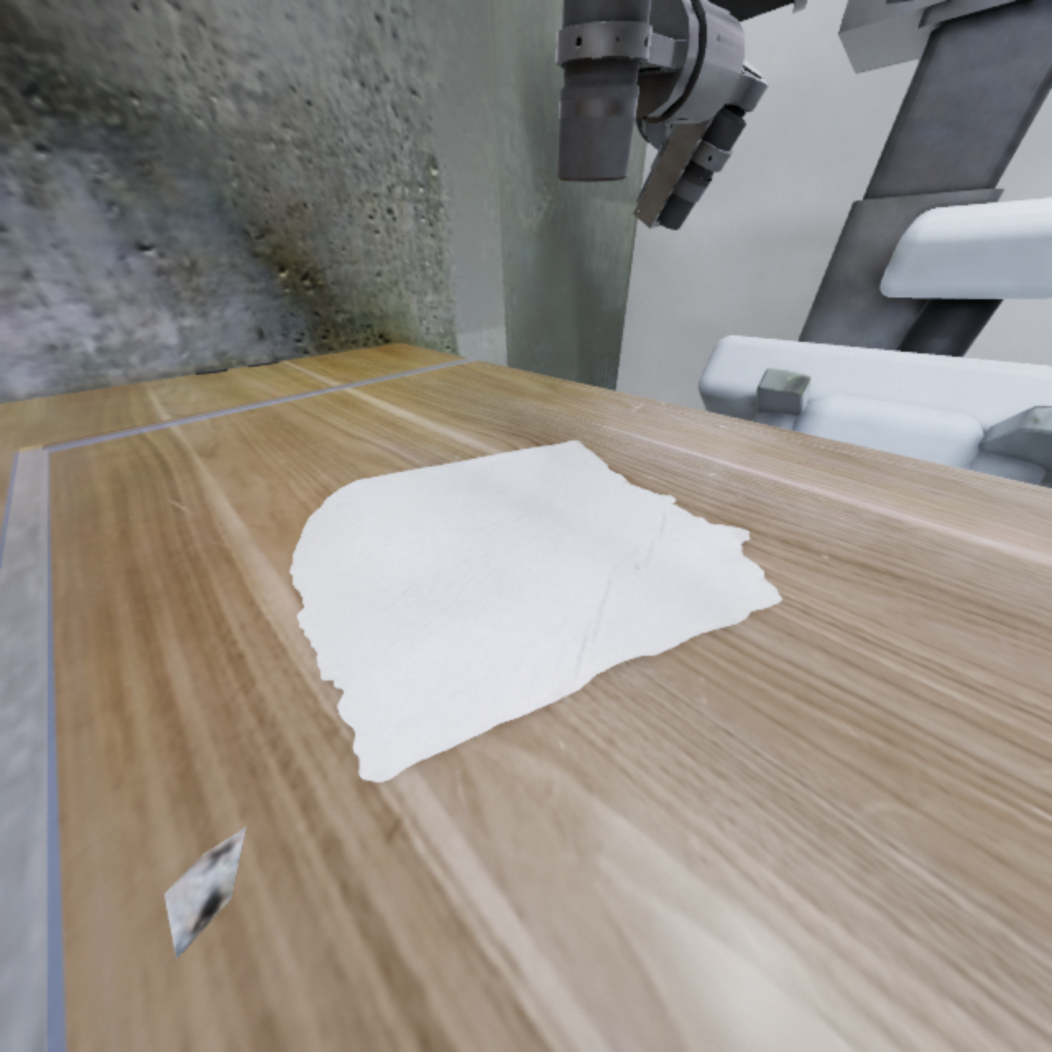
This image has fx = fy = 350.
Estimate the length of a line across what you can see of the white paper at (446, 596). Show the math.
Actual size ≈ 20.7 cm
Edge pixels: (317, 654), (670, 496)
Apparent size = √((670 - 317)² + (654 - 496)²) = 387 px
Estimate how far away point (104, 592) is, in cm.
16.9
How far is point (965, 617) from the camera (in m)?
0.154
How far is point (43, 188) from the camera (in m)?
0.376
